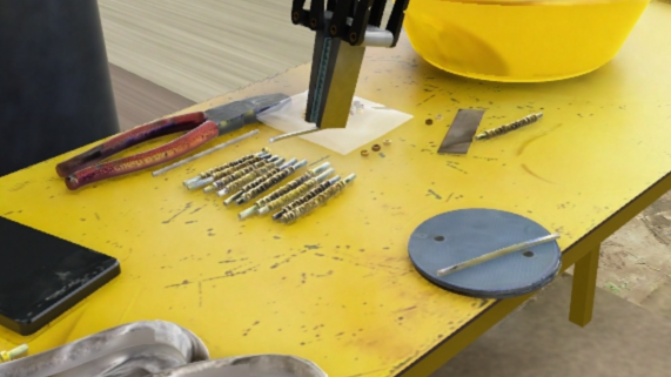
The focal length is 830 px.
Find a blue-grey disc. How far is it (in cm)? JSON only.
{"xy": [490, 227], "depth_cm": 50.3}
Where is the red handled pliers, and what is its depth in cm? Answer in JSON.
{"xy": [78, 177], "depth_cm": 57.6}
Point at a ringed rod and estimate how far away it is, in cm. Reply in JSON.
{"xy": [241, 182], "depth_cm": 56.9}
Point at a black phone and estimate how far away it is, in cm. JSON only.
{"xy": [49, 273], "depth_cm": 47.6}
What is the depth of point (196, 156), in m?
0.61
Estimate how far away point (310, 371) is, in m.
0.38
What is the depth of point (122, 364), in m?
0.41
